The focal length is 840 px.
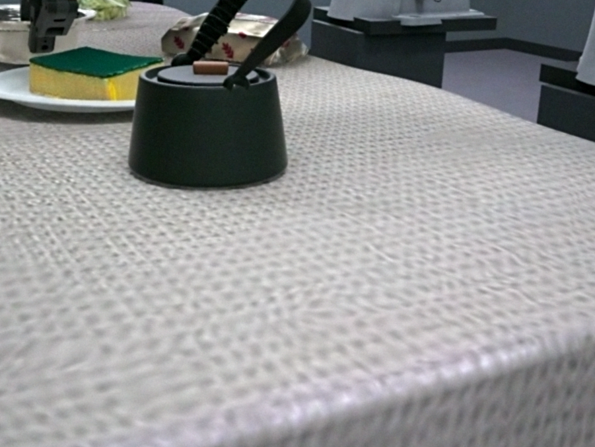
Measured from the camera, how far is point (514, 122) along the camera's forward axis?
0.627m

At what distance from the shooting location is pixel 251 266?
1.192 ft

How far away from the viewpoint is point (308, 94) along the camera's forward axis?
70.4 centimetres

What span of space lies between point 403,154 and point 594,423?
0.244m

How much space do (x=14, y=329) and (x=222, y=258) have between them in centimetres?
9.9

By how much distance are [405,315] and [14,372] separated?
143mm

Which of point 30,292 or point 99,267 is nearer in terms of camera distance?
point 30,292

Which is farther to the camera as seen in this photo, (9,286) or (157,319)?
(9,286)

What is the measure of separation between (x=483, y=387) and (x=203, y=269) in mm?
128

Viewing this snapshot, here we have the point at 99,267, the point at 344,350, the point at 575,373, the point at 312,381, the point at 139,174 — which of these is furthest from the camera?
the point at 139,174

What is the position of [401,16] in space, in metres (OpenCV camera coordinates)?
(0.137, -0.273, 1.105)

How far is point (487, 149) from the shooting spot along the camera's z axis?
1.824 ft

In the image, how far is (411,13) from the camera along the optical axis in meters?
1.127

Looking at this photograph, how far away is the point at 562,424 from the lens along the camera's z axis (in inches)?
12.82

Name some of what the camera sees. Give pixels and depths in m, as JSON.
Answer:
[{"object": "white plate", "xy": [20, 84], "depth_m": 0.682}, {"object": "black kettle", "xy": [184, 123], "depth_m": 0.452}]

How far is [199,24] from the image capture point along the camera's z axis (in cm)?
86.0

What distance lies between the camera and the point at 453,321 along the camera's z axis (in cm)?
32.0

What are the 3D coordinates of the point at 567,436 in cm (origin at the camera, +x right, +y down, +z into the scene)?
(10.5, 8.3, 32.9)
